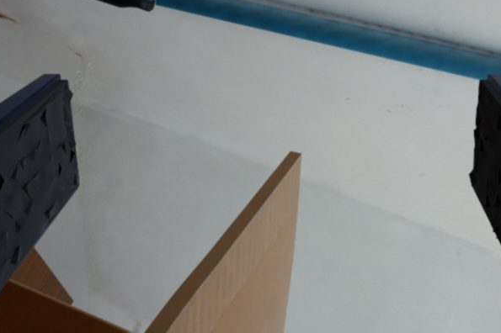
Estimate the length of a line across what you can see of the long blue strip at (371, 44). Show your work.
Physical size ≈ 2.2 cm
Edges: (369, 54), (375, 29)
Apparent size = √((375 − 369)² + (54 − 29)²) = 26 px
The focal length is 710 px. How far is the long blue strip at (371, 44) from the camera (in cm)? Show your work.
Depth = focal length × physical size / apparent size = 710 × 2.2 / 26 = 60.1 cm
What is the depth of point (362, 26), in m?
0.627
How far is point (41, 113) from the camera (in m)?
0.137
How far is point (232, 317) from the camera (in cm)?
26.9
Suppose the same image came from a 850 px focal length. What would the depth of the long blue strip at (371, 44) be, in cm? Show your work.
Depth = focal length × physical size / apparent size = 850 × 2.2 / 26 = 71.9 cm
